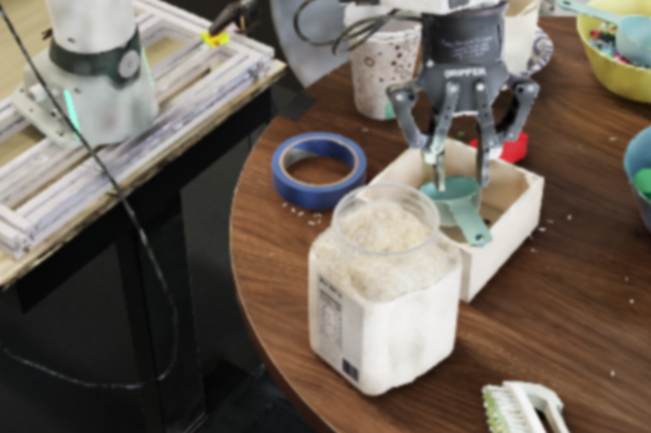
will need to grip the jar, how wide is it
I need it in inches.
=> 4.9
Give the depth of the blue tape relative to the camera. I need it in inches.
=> 43.2
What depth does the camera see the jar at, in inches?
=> 33.4
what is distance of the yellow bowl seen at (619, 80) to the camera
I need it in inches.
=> 48.2
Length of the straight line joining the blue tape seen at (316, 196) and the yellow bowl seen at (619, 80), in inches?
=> 15.2
